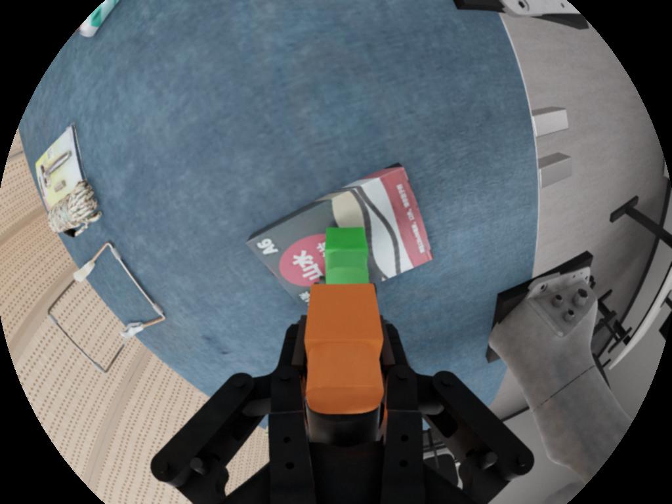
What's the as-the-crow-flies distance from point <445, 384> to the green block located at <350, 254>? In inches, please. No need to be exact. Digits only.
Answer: 4
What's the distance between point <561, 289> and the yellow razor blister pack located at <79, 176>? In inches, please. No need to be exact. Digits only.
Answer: 28
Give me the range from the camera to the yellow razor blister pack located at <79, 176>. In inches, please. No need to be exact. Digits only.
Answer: 7
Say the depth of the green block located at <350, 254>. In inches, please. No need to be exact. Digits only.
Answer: 6
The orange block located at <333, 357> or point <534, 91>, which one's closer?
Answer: orange block located at <333, 357>
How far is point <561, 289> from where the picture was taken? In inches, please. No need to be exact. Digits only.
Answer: 9
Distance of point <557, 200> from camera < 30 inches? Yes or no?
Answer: No.
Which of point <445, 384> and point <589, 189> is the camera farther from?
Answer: point <589, 189>
